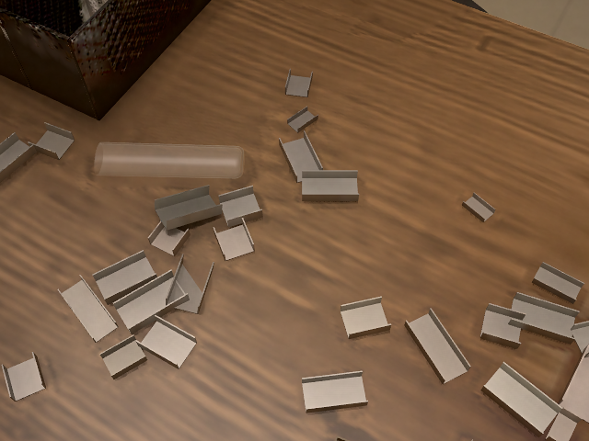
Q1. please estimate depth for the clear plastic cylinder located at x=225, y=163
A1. 10.5in

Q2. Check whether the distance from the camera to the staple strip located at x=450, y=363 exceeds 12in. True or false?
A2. false

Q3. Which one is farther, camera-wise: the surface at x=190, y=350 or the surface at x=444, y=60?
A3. the surface at x=444, y=60

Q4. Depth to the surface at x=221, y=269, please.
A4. 9.9in

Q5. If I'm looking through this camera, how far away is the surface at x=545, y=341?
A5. 9.3in

